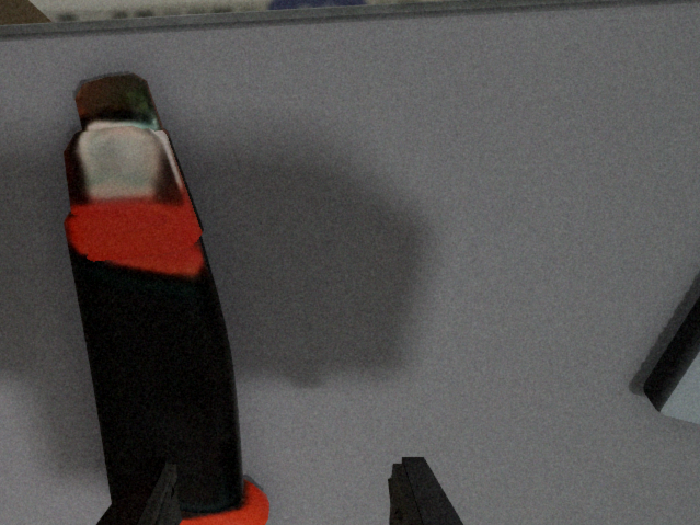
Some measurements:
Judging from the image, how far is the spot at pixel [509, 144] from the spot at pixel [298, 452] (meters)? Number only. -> 0.105
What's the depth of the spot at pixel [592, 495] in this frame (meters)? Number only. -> 0.227
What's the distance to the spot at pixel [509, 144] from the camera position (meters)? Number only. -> 0.178
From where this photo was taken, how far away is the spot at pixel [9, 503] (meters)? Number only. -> 0.217
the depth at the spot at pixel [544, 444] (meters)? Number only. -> 0.218
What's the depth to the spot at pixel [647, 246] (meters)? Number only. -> 0.191
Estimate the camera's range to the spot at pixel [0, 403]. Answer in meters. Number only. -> 0.202
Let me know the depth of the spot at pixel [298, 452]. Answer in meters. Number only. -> 0.214
